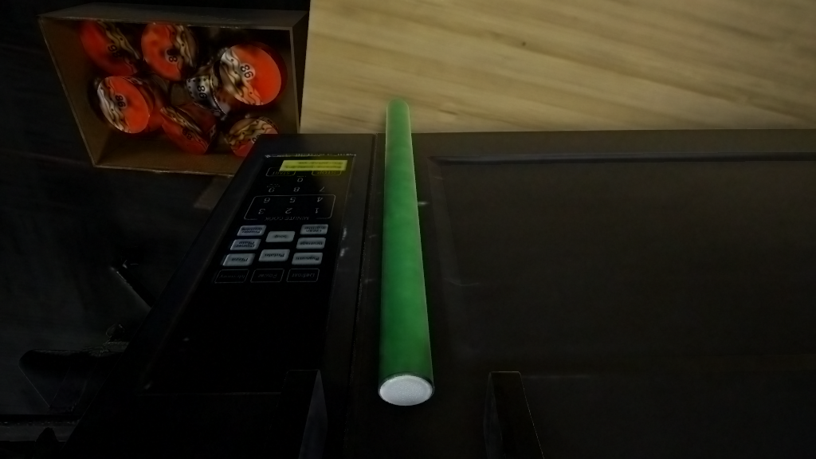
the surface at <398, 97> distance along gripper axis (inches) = 9.3
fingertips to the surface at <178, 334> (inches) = 3.8
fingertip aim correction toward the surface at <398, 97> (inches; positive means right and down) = [-0.2, -1.0]
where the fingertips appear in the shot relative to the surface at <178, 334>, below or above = below
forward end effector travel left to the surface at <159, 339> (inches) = 1.6
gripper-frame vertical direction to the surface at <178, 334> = down
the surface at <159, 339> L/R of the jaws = left
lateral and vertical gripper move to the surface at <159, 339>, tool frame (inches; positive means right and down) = [-3.5, 0.8]
